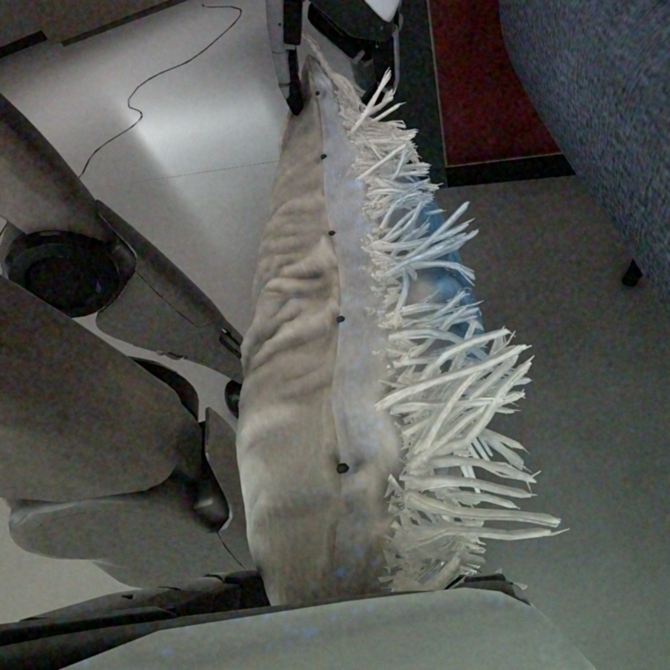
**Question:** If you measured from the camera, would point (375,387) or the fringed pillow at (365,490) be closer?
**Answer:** the fringed pillow at (365,490)

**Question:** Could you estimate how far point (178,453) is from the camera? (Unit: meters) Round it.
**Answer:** 0.20 meters

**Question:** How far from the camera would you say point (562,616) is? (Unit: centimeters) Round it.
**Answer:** 40 centimeters

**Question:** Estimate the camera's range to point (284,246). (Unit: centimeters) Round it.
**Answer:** 26 centimeters

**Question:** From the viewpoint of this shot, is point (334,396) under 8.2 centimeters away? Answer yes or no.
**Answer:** no

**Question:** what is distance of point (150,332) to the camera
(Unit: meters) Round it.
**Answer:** 0.45 meters

